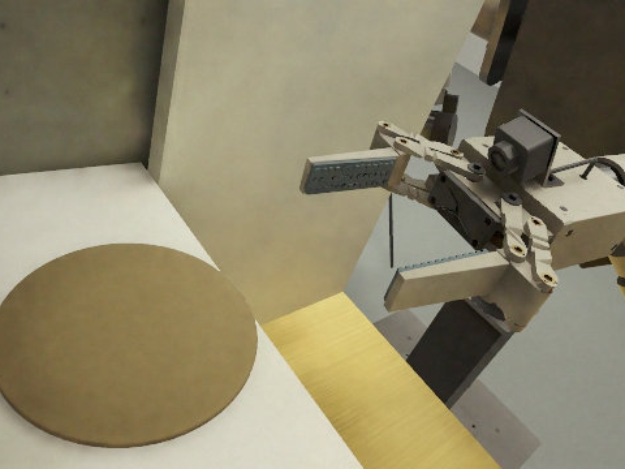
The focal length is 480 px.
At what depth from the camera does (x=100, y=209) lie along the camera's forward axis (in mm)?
247

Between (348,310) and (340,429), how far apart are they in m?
0.193

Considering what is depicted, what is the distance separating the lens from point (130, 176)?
0.275 metres

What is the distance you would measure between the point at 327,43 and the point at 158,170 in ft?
0.408

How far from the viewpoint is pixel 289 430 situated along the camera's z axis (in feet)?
0.604

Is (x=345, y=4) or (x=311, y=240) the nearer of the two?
(x=345, y=4)

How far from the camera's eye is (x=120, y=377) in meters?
0.177

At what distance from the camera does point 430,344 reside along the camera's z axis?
3.317ft

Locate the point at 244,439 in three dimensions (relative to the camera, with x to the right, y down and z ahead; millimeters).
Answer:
(-25, 74, 176)

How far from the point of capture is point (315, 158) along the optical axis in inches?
9.88

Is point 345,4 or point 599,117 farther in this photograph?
point 599,117

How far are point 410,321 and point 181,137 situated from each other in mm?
1260

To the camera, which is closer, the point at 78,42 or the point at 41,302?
the point at 41,302

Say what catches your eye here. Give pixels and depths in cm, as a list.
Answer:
- round brown coaster (150, 332): 19.5 cm

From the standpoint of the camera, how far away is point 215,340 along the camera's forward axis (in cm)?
20.1

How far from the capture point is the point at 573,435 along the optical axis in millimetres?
1681

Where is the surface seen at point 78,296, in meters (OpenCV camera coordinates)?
(-0.095, 0.025, 0.198)

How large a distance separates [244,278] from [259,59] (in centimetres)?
18.8
